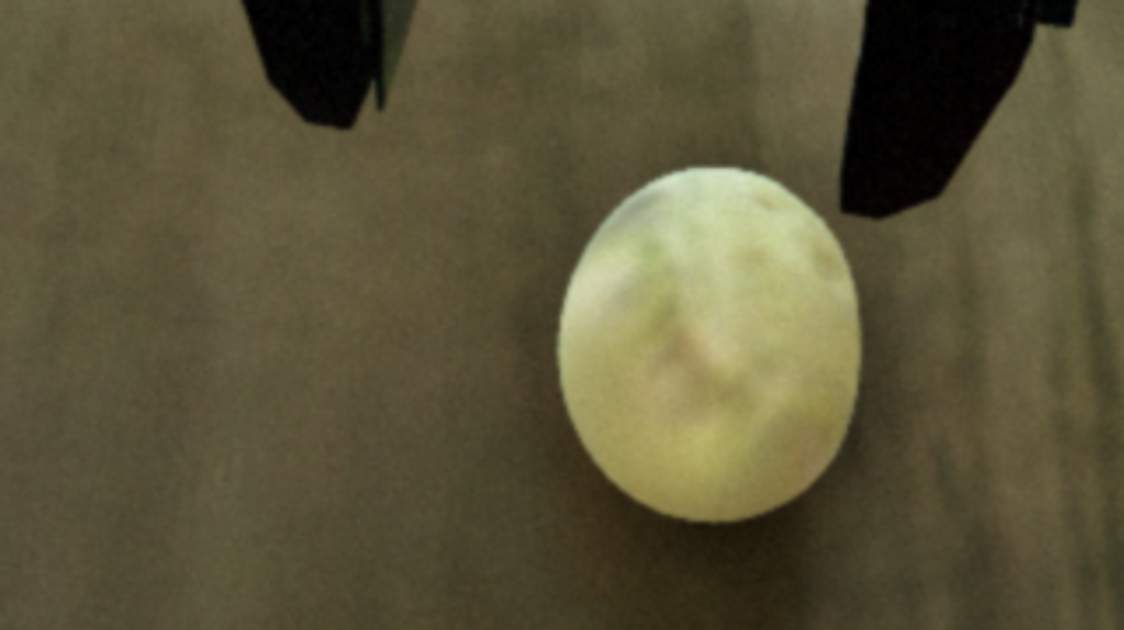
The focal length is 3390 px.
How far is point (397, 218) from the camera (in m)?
0.46
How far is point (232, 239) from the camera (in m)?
0.45
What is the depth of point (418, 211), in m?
0.46
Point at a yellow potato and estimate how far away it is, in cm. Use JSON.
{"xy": [754, 330], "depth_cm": 41.3}
